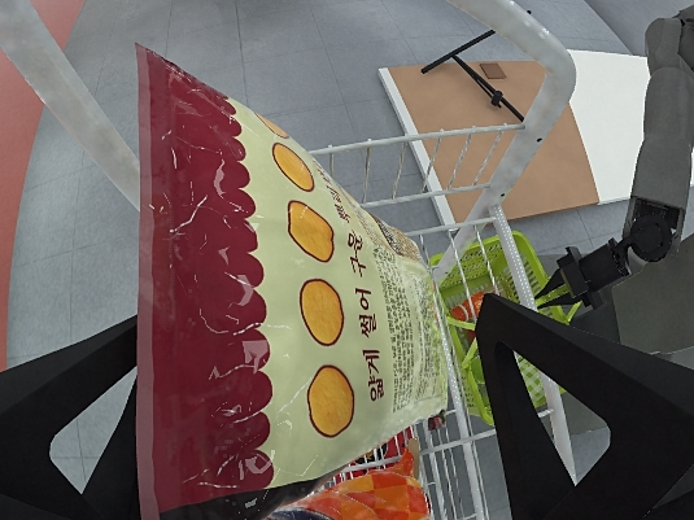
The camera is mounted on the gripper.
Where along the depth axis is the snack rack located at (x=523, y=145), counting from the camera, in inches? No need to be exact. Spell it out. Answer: Ten inches
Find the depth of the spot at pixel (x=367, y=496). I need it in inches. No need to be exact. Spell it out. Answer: Seven inches
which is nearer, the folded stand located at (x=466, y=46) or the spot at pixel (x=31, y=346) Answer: The spot at pixel (x=31, y=346)
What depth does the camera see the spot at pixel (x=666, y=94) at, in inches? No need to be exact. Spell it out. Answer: Eighteen inches
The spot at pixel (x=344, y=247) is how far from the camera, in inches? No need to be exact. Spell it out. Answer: Five inches
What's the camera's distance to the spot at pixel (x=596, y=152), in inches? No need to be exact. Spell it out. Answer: Fifty-six inches
